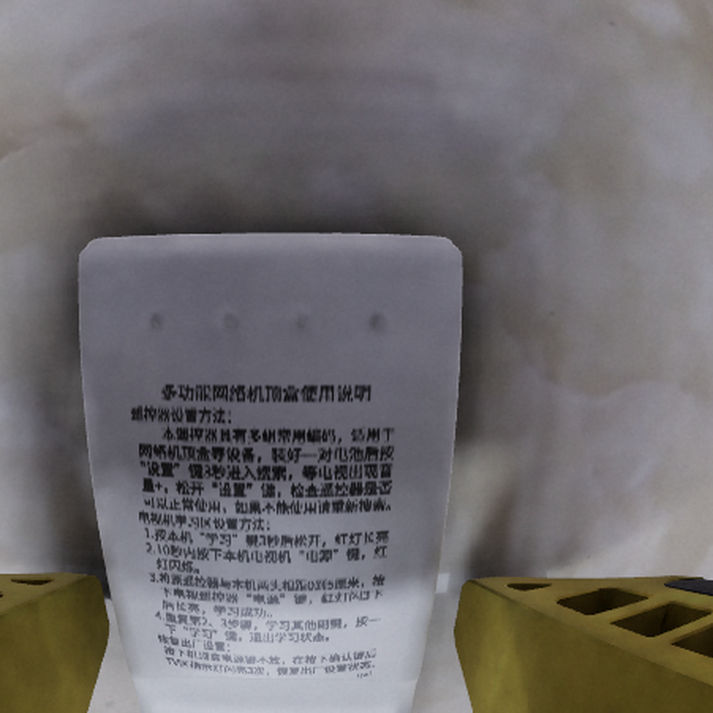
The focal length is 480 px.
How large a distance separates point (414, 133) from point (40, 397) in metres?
0.074

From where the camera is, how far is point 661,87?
0.242 ft

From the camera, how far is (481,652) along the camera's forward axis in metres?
0.064

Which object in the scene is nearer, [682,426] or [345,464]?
[345,464]

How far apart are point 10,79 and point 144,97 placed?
28 millimetres

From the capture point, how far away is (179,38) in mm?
61

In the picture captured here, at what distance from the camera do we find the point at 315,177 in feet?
0.222

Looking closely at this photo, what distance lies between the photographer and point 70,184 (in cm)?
6.2

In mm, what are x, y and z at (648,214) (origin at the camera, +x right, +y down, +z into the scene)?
(56, -26, 76)

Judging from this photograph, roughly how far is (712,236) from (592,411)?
4.7 centimetres

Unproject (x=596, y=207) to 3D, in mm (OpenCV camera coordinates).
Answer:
(43, -26, 75)

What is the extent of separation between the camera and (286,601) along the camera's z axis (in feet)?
0.184

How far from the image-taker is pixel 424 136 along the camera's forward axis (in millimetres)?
69

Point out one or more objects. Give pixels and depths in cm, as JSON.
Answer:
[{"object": "long white remote control", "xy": [332, 487], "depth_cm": 5.6}]

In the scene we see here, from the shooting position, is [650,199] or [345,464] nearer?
[345,464]

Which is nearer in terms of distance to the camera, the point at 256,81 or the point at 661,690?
the point at 661,690

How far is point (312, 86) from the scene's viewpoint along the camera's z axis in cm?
6.6
